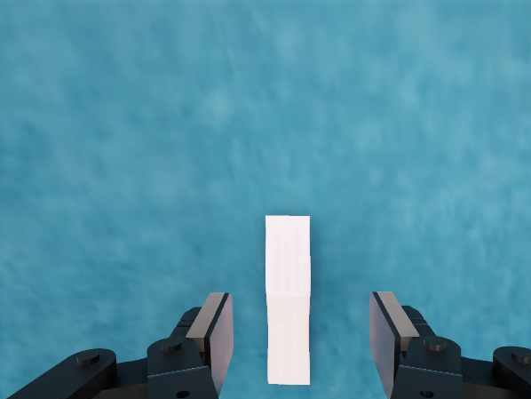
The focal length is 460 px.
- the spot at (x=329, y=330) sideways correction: 0.013 m to the right.
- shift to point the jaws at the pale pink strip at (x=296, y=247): 0.002 m to the left, 0.018 m up.
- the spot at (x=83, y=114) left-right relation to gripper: Left.
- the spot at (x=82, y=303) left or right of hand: Left.
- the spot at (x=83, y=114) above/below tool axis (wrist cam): 0.070 m up.
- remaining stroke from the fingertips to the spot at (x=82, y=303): 0.036 m.
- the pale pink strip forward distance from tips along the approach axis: 0.031 m.
